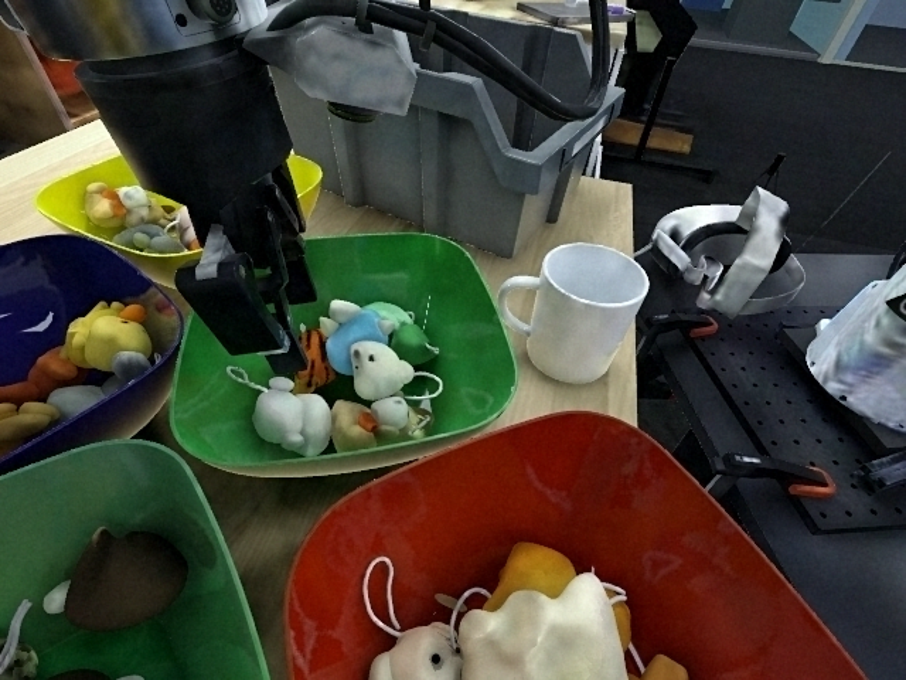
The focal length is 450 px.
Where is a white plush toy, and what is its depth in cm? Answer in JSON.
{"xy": [300, 434], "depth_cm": 29.6}
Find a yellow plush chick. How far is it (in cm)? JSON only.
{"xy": [122, 332], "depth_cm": 29.7}
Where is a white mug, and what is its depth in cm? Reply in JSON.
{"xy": [571, 286], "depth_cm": 38.8}
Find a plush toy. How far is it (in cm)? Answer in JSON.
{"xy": [356, 332], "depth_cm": 31.0}
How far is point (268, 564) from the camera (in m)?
0.262
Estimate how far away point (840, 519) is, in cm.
40.6
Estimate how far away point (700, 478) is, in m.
0.605
